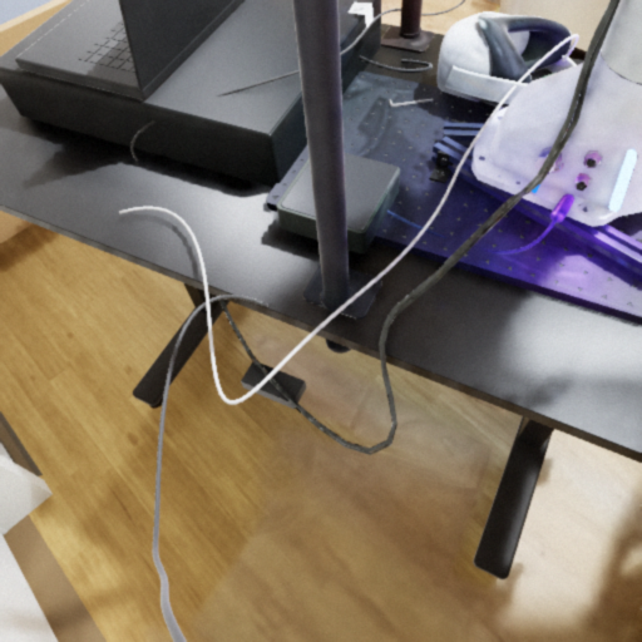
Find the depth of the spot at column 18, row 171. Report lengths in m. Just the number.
0.786

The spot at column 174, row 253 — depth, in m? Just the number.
0.673

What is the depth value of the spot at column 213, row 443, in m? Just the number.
1.315

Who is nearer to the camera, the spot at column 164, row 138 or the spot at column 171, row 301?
spot at column 164, row 138

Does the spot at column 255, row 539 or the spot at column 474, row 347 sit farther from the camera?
spot at column 255, row 539

